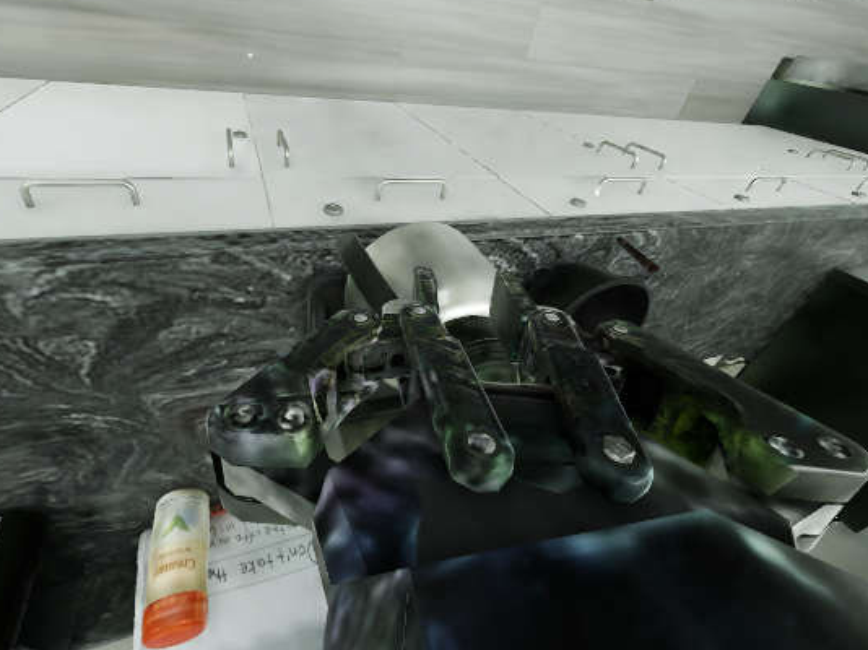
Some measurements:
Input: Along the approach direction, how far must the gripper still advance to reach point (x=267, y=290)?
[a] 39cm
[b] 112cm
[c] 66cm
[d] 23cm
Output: d
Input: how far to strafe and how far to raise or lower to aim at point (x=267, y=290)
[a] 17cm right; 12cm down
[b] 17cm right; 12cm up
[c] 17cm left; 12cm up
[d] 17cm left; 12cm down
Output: d
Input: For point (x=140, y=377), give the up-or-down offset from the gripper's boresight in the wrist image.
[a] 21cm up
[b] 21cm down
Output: b
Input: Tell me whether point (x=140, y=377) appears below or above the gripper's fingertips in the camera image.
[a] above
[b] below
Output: b
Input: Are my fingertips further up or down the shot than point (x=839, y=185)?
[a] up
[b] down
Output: b
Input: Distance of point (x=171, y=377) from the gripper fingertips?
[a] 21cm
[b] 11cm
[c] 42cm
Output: c
